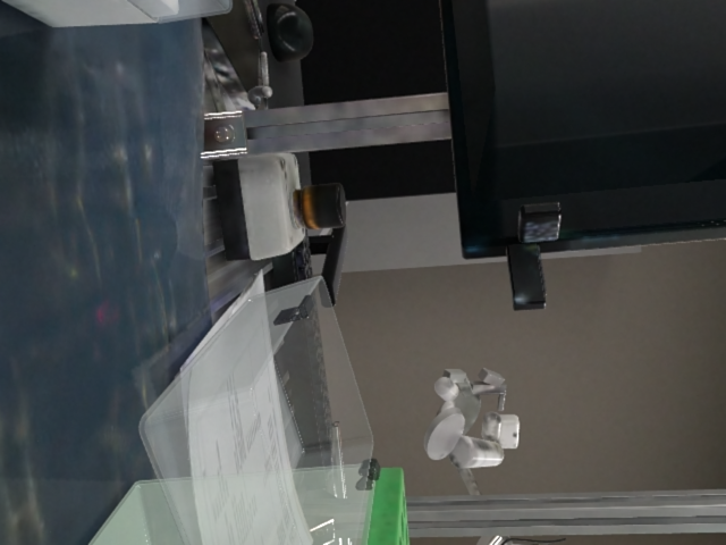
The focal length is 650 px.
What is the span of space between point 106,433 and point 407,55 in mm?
1238

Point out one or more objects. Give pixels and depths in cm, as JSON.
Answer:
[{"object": "mouse", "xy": [283, 21], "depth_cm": 66.3}, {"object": "stop switch box", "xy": [261, 231], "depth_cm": 48.9}]

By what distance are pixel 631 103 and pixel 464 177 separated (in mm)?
99

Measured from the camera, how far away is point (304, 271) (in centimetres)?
63.4

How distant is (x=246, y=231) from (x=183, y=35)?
15.1 centimetres

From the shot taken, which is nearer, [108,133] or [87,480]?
[87,480]

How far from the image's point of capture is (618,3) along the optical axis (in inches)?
15.40

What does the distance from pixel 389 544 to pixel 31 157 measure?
21.3cm

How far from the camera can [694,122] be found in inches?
13.84

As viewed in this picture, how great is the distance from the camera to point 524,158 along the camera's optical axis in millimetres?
362

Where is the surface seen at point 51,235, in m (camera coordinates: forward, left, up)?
(0.275, 0.132, 0.016)

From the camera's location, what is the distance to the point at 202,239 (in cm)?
44.2

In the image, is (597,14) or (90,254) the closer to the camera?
(90,254)

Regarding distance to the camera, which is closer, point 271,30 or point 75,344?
point 75,344

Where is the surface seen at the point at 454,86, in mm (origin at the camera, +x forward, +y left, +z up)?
(410, -58, 117)

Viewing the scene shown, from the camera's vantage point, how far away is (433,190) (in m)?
1.553

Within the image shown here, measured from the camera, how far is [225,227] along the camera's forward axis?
0.491 metres

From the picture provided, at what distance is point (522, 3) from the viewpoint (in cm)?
40.5
